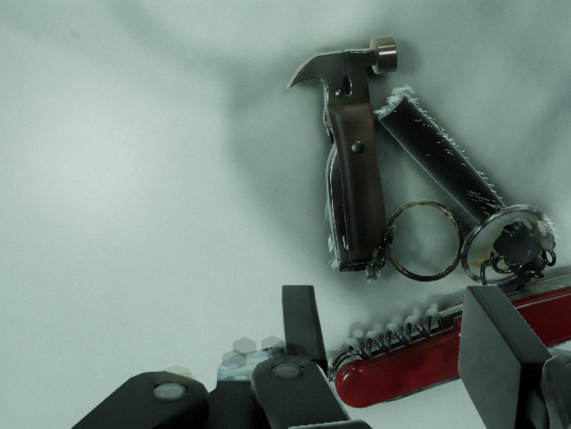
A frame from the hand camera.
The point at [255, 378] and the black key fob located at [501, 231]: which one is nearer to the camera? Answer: point at [255, 378]
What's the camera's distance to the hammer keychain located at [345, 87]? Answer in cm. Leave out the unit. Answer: 22.8
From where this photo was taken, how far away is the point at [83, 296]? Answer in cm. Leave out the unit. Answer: 24.9
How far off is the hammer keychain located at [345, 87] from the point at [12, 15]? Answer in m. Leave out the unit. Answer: 0.099
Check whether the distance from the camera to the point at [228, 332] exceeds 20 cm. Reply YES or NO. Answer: YES
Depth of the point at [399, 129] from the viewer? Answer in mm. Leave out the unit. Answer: 231
